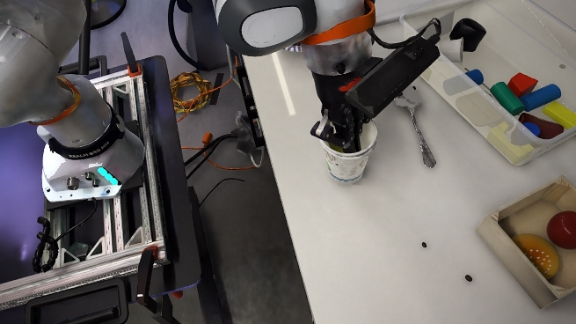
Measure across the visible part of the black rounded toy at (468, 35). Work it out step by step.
True span ≈ 5.8 cm
Edge pixels: (454, 26), (480, 43)
Span in the image = √((480 - 454)² + (43 - 26)²) = 31 px
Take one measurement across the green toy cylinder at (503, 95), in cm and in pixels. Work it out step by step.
True span ≈ 6.5 cm
Edge pixels: (494, 84), (519, 113)
Span in the image = √((519 - 494)² + (113 - 84)²) = 38 px
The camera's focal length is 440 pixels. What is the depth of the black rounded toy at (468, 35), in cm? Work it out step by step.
Distance = focal length × true span / span in the image = 440 × 5.8 / 31 = 82.3 cm
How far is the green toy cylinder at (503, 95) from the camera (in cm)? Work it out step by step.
Distance = focal length × true span / span in the image = 440 × 6.5 / 38 = 75.3 cm
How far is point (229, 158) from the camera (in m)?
1.86
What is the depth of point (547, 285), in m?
0.58
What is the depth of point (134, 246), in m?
0.84
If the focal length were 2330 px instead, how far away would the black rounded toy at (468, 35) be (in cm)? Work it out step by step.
Distance = focal length × true span / span in the image = 2330 × 5.8 / 31 = 435.9 cm
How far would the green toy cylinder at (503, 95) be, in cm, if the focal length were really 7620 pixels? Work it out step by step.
Distance = focal length × true span / span in the image = 7620 × 6.5 / 38 = 1303.4 cm
